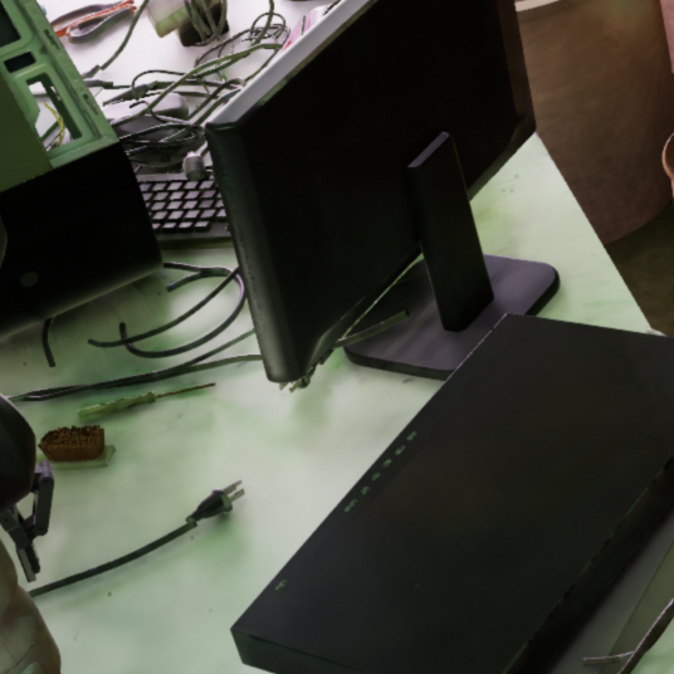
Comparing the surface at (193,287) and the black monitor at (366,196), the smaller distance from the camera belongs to the black monitor at (366,196).
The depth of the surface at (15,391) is 2.3 m.
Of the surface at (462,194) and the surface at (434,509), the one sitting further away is the surface at (462,194).
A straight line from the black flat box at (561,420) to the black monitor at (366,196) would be 0.3 m long.
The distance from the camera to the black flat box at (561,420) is 1.9 m.
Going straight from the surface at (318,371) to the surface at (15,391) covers 0.3 m.
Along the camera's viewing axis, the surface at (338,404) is 2.2 m out.
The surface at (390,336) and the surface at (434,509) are 0.4 m apart.
